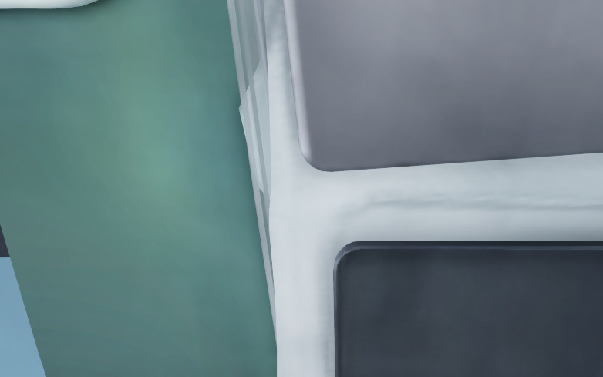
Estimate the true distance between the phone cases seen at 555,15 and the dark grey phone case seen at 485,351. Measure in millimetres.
131 mm
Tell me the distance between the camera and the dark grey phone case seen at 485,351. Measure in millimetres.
121 mm
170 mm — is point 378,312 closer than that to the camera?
Yes
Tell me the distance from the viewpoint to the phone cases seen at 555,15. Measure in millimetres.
87 mm
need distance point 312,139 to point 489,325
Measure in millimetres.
107 mm
